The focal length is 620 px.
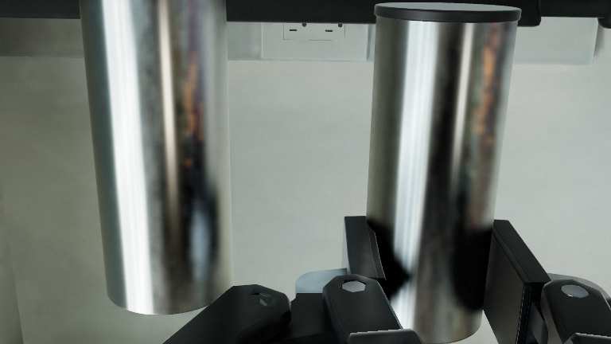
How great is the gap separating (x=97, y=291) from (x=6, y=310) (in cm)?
11.3

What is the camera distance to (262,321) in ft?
0.364

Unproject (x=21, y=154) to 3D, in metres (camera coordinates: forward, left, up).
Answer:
(0.767, 0.349, 0.021)

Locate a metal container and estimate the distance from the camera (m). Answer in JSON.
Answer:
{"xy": [426, 234], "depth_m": 0.145}

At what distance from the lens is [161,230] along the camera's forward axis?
0.457 feet

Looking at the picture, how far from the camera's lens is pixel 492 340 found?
2.754ft

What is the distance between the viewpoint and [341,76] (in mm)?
733

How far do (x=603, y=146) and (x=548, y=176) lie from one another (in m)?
0.073

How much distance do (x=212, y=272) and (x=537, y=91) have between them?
667 millimetres

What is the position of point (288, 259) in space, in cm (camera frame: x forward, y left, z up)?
(80.6, 2.2, -11.4)

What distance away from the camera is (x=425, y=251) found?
146mm

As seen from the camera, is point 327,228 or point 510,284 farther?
point 327,228

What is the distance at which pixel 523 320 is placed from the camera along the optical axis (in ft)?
0.434

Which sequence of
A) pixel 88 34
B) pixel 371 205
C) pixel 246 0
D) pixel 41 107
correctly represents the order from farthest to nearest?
1. pixel 41 107
2. pixel 246 0
3. pixel 371 205
4. pixel 88 34

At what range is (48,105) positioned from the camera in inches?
29.43

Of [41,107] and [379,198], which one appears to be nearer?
[379,198]

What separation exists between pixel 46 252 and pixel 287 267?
0.313 meters

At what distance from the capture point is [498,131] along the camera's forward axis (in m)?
0.142
